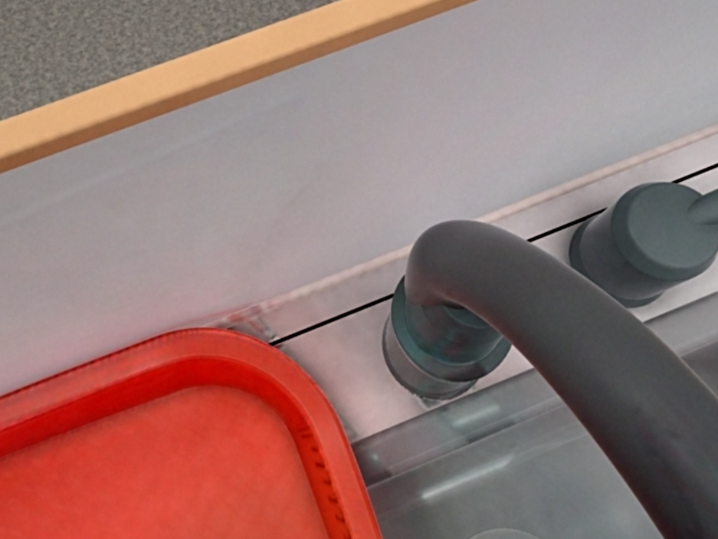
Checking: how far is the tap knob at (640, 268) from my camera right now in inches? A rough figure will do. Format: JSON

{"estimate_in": 8}

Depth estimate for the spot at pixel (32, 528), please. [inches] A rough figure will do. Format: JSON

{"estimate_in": 8}

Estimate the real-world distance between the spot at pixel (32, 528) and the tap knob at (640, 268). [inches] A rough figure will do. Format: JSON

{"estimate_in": 9}

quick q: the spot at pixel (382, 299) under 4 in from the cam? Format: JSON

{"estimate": false}

